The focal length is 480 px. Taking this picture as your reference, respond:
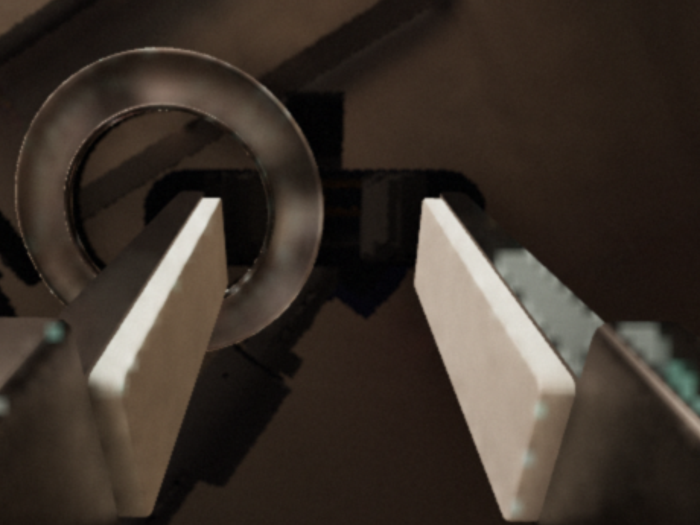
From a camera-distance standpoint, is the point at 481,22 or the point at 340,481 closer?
the point at 481,22

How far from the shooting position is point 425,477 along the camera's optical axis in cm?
12.5

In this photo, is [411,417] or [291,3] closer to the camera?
[291,3]

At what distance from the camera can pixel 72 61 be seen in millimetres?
93

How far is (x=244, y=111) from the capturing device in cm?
9.7

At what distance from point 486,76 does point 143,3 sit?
71mm

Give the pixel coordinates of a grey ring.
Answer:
[125,95]

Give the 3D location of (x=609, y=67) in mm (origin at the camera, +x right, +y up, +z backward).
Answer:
(53, 40, -102)

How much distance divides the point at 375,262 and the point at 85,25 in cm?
7.8

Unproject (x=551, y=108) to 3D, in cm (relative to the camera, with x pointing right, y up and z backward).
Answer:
(4.2, 3.2, -10.3)

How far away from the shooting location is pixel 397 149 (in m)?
0.103

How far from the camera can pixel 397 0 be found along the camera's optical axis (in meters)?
0.095

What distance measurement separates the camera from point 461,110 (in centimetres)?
10.2

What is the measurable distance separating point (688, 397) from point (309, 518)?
0.376ft

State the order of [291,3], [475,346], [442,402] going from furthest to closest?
[442,402]
[291,3]
[475,346]

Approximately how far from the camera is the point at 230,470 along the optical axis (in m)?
0.121

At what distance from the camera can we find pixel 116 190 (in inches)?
3.95
